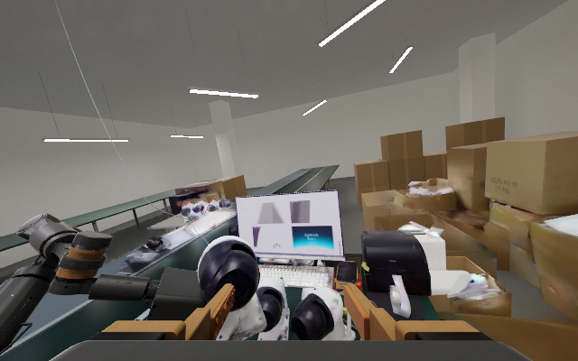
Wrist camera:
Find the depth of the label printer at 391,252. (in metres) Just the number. 0.769
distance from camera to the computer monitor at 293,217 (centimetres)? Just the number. 94.2
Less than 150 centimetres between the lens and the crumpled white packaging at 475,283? yes
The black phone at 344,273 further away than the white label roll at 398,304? yes
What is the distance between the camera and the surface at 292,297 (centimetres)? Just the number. 85.0
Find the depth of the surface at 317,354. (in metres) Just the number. 0.052
